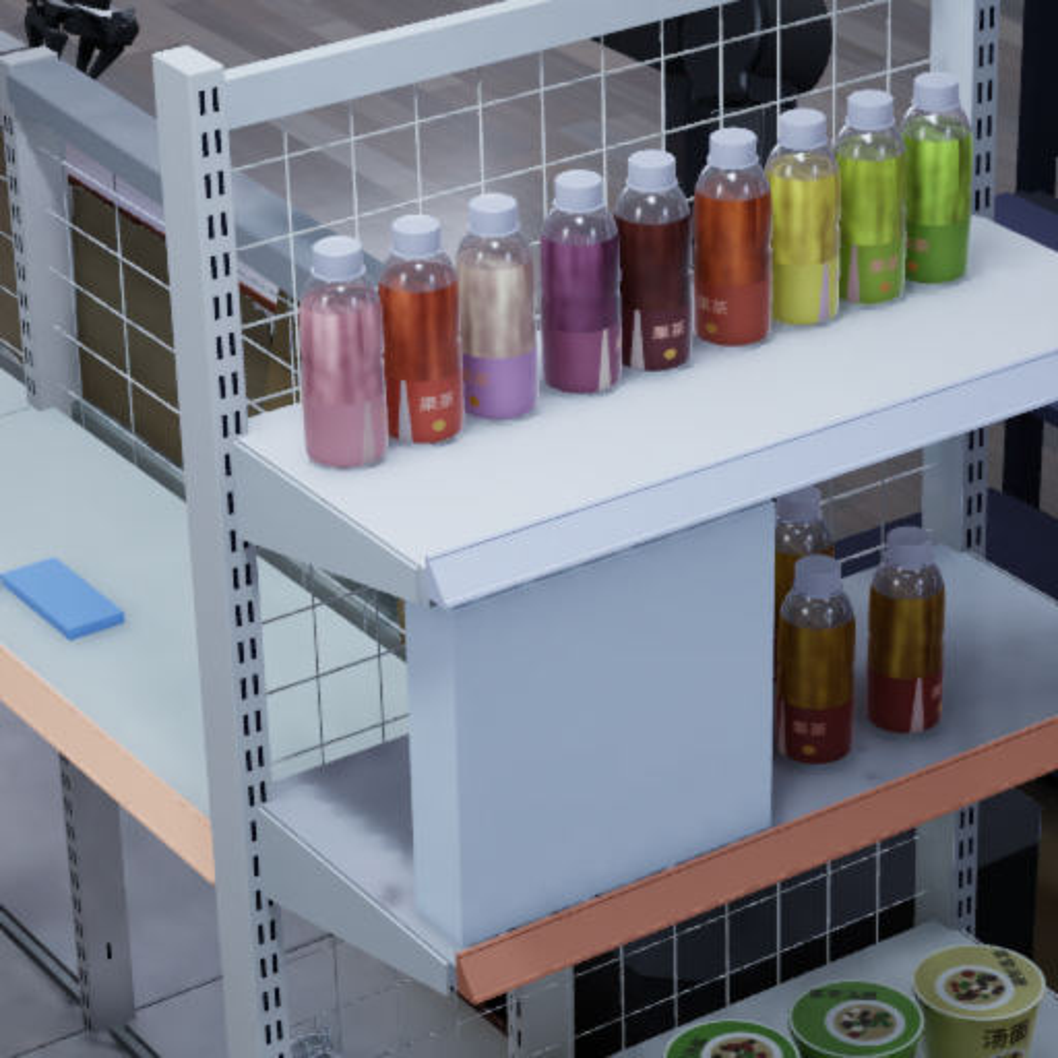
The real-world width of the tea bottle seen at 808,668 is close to 0.2 feet.
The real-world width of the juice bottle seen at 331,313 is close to 0.2 feet.
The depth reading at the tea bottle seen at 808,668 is 9.9 feet.
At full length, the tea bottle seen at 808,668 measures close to 0.6 feet.
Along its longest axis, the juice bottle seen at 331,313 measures 0.6 feet.
